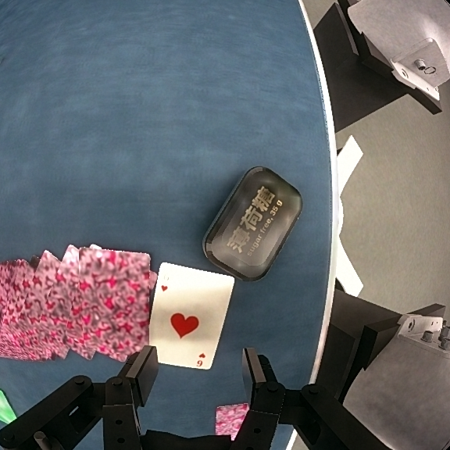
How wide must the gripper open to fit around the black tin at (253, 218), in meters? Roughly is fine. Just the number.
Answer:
0.05
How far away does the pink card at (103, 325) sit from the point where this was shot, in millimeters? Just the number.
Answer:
147
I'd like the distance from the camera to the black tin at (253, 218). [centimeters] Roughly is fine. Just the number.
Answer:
14
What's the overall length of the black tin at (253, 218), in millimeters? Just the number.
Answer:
73
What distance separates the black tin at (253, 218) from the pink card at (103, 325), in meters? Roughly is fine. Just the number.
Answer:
0.14
